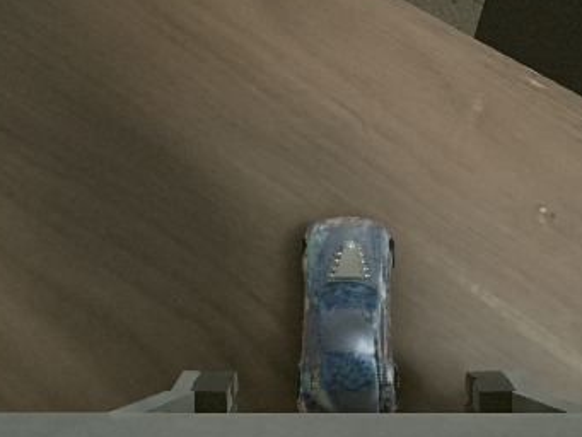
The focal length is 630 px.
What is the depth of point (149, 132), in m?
0.263
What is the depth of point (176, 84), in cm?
27.5
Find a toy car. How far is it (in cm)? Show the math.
Location: (360, 267)
Opposite edges: (303, 314), (388, 314)
Span in pixels = 388 − 303 = 85 px
Actual span ≈ 2.9 cm
Distance from the camera = focal length × actual span ÷ span in pixels = 630 × 2.9 ÷ 85 = 21.5 cm
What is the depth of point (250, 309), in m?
0.227
